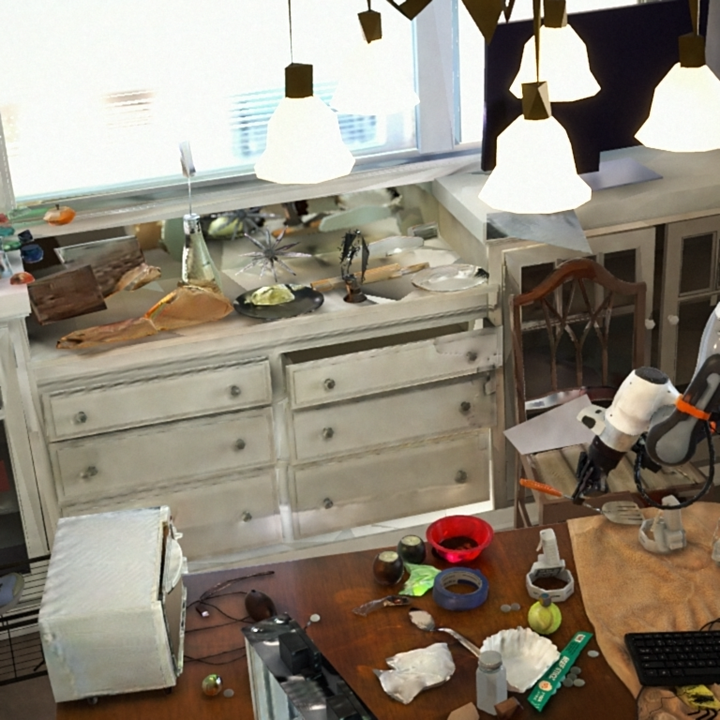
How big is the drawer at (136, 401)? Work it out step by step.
Actual size ≈ 63.8 cm
Endpoints: (46, 417), (270, 378)
Apparent size = sqrt((270 - 46)^2 + (417 - 378)^2) = 227 px
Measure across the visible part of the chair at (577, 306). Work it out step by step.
Actual size ≈ 42.4 cm
Endpoints: (575, 257), (583, 395)
Apparent size = sqrt((583 - 575)^2 + (395 - 257)^2) = 138 px
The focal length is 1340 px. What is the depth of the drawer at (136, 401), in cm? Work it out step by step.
Depth = focal length * actual size / apparent size = 1340 * 63.8 / 227 = 376.6 cm
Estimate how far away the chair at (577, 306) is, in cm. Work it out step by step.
Depth = focal length * actual size / apparent size = 1340 * 42.4 / 138 = 411.7 cm
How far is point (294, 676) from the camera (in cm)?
214.0
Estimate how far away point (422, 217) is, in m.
4.296
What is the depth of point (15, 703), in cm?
372.0
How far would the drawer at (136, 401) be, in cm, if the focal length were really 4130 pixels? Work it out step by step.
Depth = focal length * actual size / apparent size = 4130 * 63.8 / 227 = 1160.8 cm
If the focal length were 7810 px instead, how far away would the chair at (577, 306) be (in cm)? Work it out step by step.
Depth = focal length * actual size / apparent size = 7810 * 42.4 / 138 = 2399.6 cm
